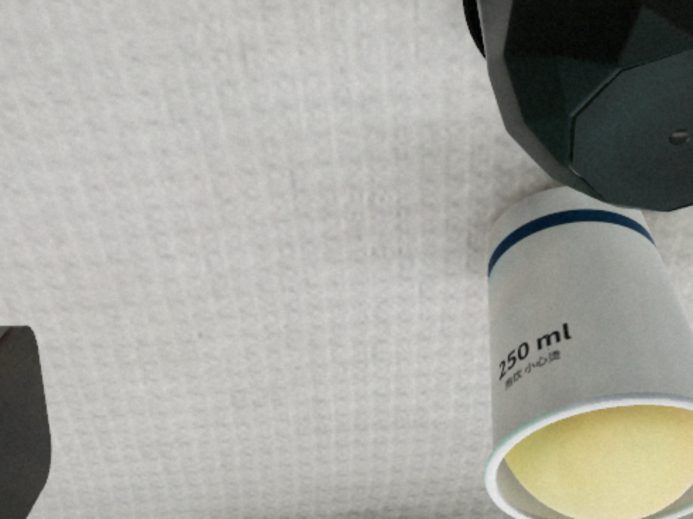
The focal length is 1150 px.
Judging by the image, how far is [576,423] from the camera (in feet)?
0.984

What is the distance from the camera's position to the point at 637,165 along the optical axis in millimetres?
244

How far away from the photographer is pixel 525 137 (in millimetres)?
250

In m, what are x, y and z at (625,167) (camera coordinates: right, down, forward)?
(0.060, -0.020, 0.244)

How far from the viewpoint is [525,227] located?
1.141 ft

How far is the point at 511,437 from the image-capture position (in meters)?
0.301

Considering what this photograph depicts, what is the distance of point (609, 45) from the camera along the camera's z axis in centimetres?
22.5

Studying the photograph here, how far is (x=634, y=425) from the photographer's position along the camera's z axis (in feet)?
0.974

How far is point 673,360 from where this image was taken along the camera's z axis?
304mm

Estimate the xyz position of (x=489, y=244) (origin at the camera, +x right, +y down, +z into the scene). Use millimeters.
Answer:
(46, -5, 367)

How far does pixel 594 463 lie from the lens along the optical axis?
300 mm
